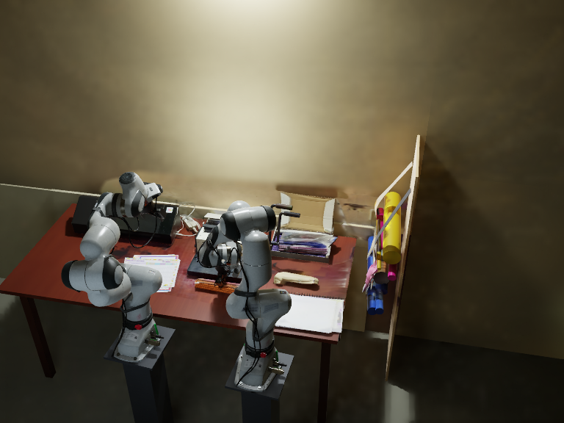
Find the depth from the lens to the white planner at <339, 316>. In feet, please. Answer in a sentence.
Its depth is about 9.1 feet.
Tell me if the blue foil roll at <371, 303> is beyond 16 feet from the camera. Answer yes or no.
no
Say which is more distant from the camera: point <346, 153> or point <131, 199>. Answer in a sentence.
Point <346, 153>, it's more distant.
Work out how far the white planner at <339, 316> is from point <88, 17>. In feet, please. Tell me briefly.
~6.1 feet
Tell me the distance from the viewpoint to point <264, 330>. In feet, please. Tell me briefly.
Looks like 7.8 feet.
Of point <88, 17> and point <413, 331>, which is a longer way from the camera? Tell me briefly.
Farther: point <413, 331>
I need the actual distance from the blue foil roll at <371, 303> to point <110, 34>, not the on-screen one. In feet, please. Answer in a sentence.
They're about 5.9 feet apart.
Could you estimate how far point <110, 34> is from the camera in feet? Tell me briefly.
About 9.7 feet.
